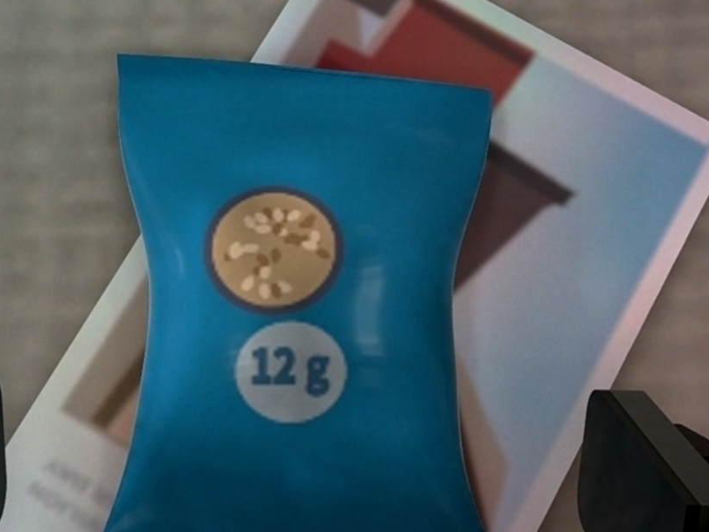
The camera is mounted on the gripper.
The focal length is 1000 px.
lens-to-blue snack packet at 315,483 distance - 0.17 meters
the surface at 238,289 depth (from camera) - 0.17 meters
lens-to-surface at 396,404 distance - 0.17 meters
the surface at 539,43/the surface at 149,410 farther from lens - The surface at 539,43
